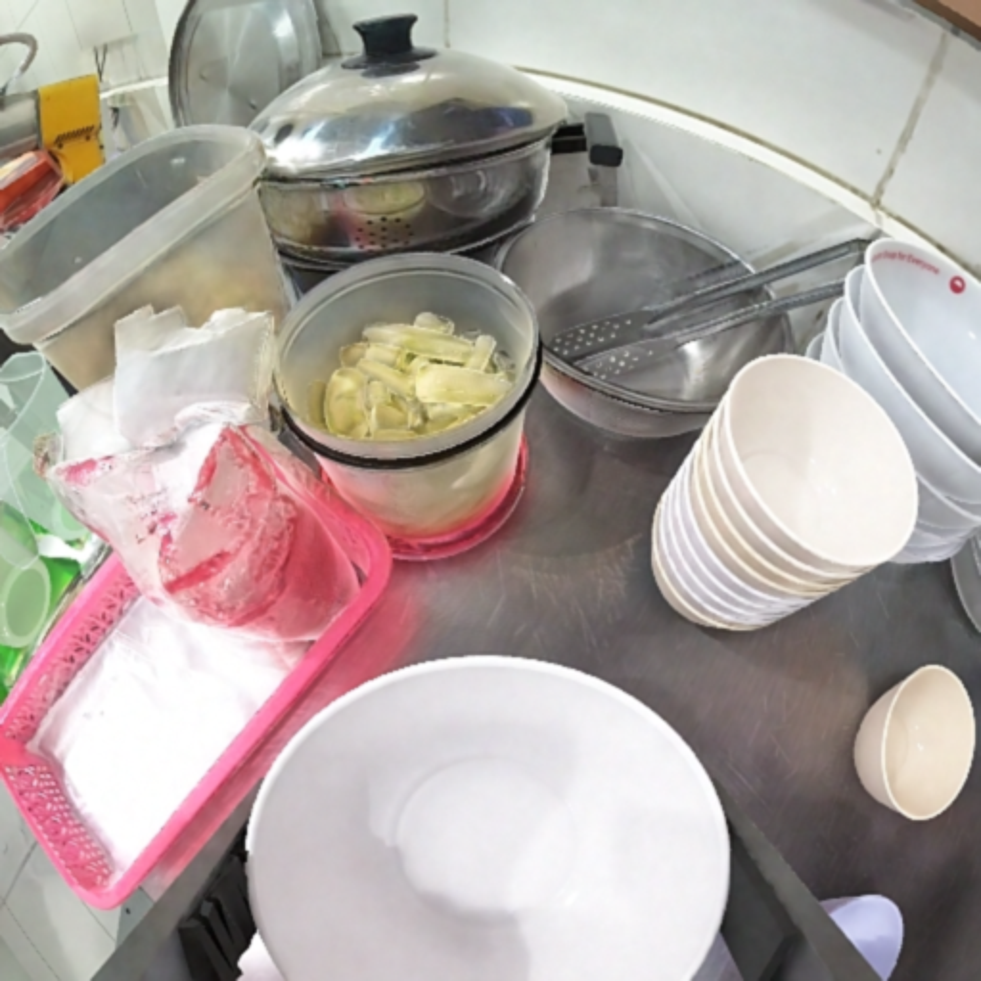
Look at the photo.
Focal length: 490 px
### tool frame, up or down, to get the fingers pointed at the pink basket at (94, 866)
Down.

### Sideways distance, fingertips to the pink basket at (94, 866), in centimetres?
22.5 cm left.

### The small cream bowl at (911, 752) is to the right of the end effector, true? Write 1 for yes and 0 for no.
1

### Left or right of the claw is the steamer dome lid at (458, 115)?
Left.

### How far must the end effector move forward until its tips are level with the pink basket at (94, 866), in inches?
2.2 in.

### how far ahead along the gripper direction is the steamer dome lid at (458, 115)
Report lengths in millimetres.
130 mm.

